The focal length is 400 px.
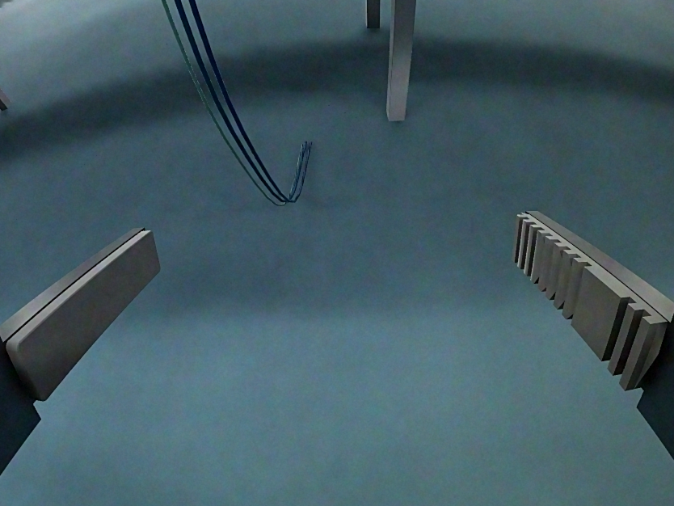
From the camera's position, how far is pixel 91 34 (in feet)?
4.236

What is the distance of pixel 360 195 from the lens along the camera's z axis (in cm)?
83.0

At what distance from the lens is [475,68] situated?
101.2 centimetres

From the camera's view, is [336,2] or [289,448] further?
[336,2]

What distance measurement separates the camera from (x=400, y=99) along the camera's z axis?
2.812 ft

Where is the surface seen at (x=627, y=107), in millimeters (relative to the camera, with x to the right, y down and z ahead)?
(898, -458, 951)

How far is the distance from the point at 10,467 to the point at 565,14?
2.221 metres

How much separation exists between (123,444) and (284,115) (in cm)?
82.4

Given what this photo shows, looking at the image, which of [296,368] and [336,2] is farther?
[336,2]

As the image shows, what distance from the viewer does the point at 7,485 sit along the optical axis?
560mm

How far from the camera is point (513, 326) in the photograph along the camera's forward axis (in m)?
0.689

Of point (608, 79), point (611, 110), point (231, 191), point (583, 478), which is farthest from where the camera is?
point (608, 79)

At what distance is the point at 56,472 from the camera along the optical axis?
1.915 feet

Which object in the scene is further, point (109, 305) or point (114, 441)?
point (114, 441)

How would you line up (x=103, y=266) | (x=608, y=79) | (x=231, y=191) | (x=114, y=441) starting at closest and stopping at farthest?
(x=103, y=266) < (x=114, y=441) < (x=231, y=191) < (x=608, y=79)

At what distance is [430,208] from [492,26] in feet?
2.648

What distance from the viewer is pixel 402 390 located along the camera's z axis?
25.61 inches

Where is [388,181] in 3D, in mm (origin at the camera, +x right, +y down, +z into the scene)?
(110, -153, 843)

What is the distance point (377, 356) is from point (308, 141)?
1.678 ft

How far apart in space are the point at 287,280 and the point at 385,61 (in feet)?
2.266

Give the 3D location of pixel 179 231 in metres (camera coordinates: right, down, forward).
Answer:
(-0.338, -0.048, 0.814)

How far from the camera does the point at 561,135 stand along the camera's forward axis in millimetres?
894

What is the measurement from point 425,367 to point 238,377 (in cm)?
33.1
